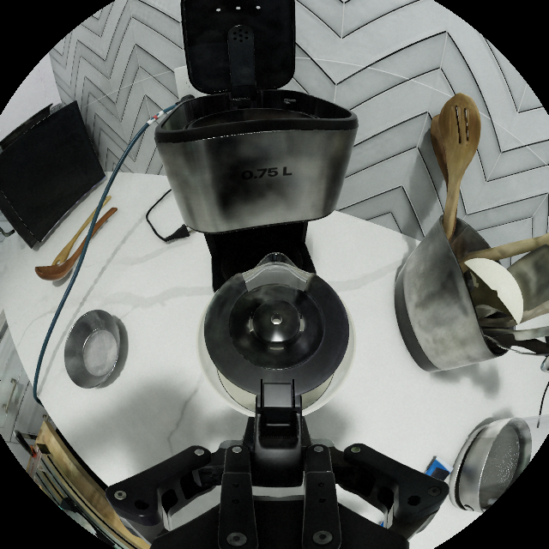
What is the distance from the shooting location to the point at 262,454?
0.09 metres

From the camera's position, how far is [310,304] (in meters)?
0.14

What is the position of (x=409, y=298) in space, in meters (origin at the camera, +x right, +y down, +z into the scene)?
(0.189, 0.033, 0.265)

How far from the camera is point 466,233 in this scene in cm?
24.5

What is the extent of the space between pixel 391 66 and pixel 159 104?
48.3 cm

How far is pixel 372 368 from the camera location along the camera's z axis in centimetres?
25.8

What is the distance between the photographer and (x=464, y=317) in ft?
0.56

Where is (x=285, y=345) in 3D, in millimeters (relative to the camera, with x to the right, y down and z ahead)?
(7, 43, 128)

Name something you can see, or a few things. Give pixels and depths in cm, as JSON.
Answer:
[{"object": "slotted wooden spoon", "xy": [462, 156], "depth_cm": 16.7}, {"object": "white rice paddle", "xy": [490, 291], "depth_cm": 17.5}, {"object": "shallow round metal dish", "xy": [100, 351], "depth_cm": 25.8}, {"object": "black boxy appliance", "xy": [75, 168], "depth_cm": 43.9}, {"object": "glass coffee pot", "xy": [268, 322], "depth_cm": 13.0}]

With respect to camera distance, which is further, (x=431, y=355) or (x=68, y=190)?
(x=68, y=190)

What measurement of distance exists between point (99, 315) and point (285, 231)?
0.34m

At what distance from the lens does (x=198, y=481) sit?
2.76 inches

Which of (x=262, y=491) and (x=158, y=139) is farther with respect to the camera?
(x=262, y=491)

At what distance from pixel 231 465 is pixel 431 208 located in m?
0.46

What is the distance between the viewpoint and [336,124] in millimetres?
102

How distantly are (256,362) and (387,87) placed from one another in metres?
0.39

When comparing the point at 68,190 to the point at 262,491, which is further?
the point at 68,190

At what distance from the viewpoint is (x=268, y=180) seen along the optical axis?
12.8 centimetres
